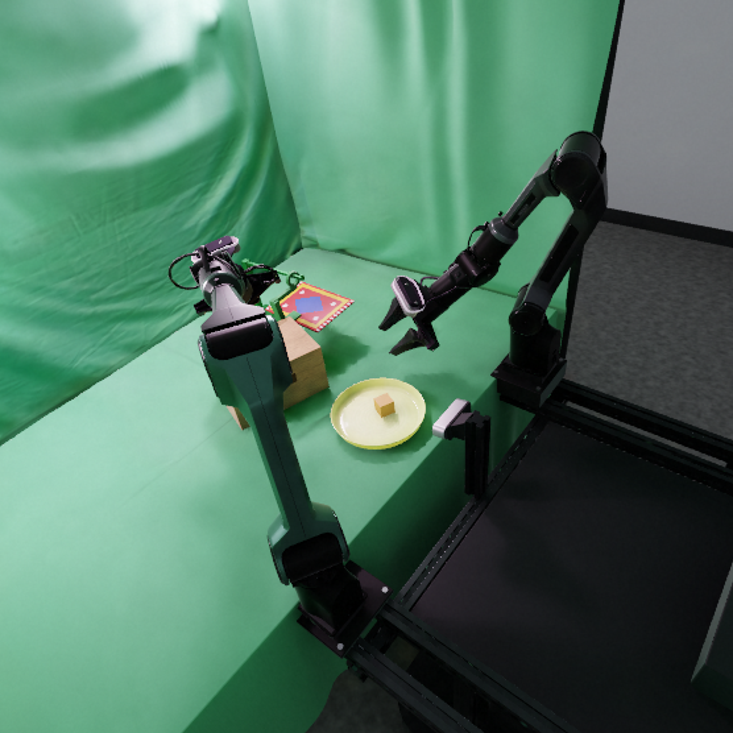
If I'm looking through this camera, how far away is the cream yellow plate at (410,409)? Answer in a sentence. I'd say 42 inches.
Camera-to-spot at pixel (593,630) range? Answer in a sentence. That's 31 inches.
From the camera, how far is the spot at pixel (720,388)? Answer in a sentence. It's about 80 inches away.
Guess how far the spot at pixel (732,649) is from the lens. Answer in a sentence. It's 27 inches away.
